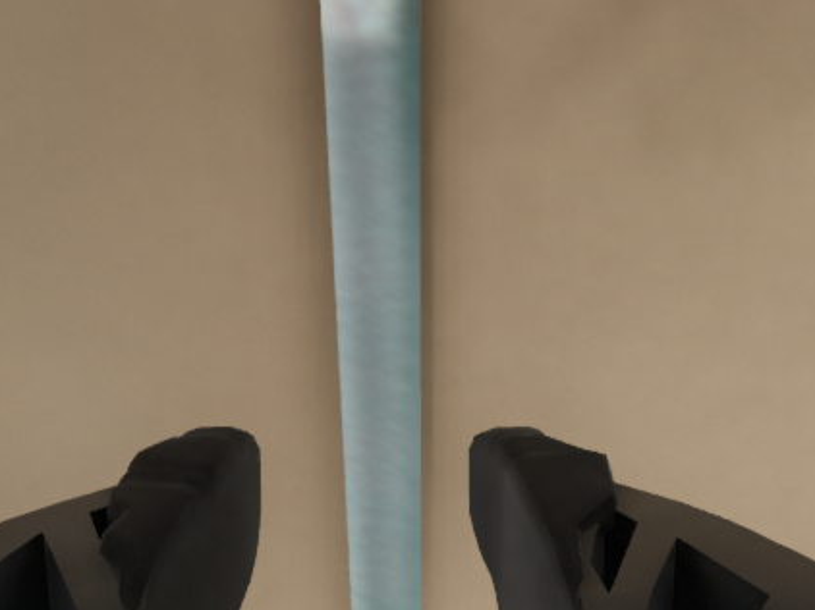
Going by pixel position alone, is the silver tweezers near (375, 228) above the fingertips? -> Yes.
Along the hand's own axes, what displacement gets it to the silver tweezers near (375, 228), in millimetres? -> Right 4 millimeters, up 12 millimeters, forward 39 millimeters.
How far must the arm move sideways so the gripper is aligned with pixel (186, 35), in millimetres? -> Left 15 millimeters.
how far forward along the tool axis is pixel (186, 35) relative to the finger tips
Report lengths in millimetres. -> 40 millimeters.
